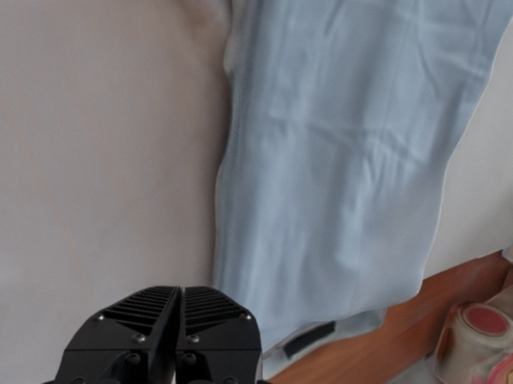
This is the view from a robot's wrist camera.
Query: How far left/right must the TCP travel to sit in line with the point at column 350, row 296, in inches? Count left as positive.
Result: -4.8
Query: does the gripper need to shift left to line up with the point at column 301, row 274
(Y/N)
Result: N
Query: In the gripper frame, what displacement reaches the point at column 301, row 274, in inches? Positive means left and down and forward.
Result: -3.0, 0.6, 4.7
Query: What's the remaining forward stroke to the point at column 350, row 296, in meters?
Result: 0.145
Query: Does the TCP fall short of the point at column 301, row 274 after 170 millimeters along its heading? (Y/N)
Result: N
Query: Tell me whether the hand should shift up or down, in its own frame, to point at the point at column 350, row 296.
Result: down
